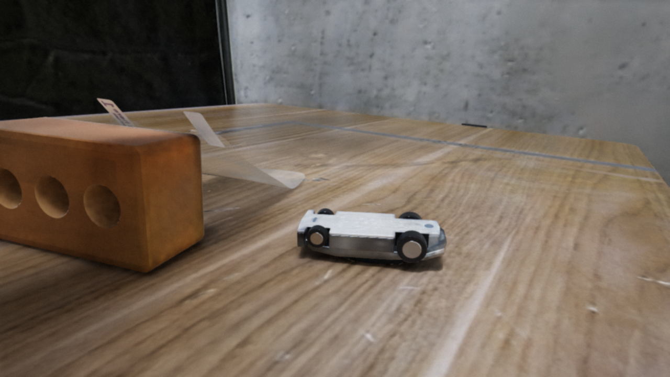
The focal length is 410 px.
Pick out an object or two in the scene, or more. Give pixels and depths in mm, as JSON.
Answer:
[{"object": "clear plastic sheet", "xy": [227, 160], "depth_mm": 230}, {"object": "orange-brown brick", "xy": [60, 203], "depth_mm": 193}]

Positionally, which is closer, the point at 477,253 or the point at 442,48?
the point at 477,253

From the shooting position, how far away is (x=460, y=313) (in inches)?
6.33

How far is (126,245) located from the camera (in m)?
0.175

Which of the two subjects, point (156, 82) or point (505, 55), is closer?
point (505, 55)

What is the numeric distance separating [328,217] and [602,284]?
13.0cm

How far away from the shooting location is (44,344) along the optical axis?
0.132 m

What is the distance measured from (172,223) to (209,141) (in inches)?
1.82

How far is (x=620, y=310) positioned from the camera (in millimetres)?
169

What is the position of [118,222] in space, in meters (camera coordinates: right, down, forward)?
(-0.090, 0.014, 0.173)

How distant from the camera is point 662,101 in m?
0.608

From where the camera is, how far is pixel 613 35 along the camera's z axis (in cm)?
62.1

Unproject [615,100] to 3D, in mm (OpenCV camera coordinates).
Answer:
(431, -135, 637)

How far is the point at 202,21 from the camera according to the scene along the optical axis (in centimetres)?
84.7

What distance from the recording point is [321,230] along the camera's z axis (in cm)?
19.2

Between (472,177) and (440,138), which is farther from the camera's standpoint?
(440,138)

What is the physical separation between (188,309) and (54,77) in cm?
61.7

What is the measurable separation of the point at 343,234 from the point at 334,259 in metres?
0.017
